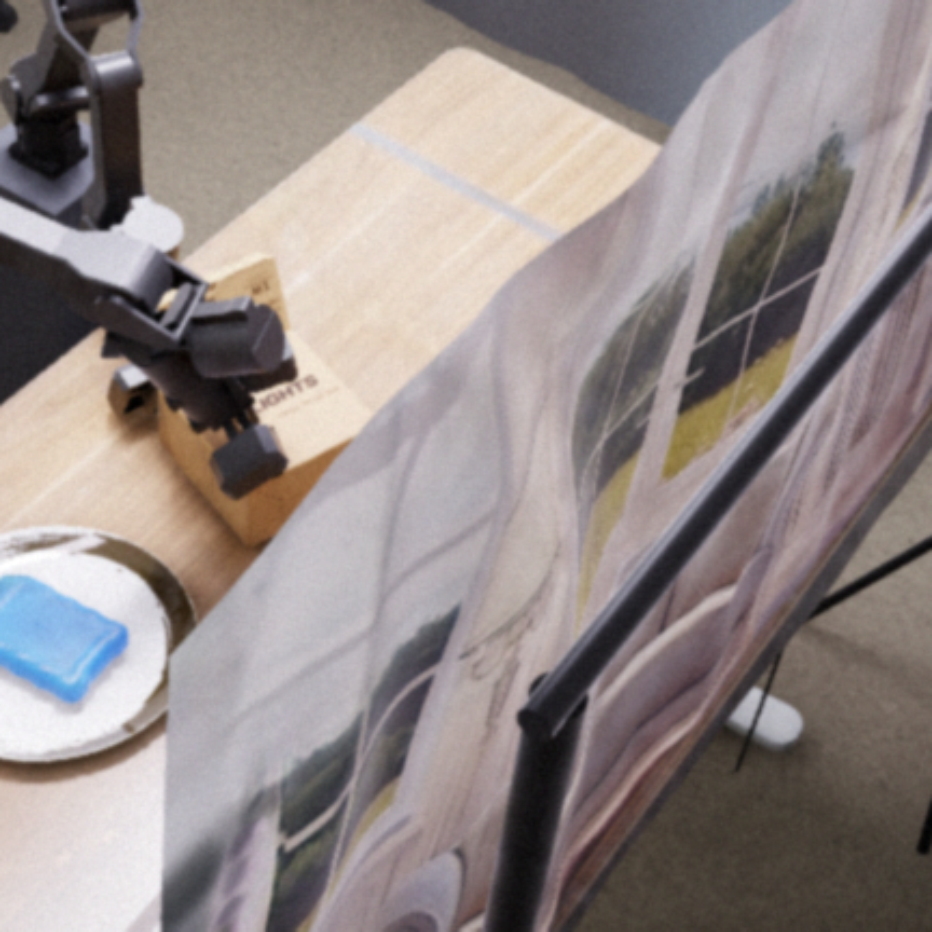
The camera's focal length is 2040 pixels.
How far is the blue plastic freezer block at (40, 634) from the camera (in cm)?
186.5
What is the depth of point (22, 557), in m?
1.873
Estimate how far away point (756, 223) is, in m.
1.324
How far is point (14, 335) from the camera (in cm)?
238.9
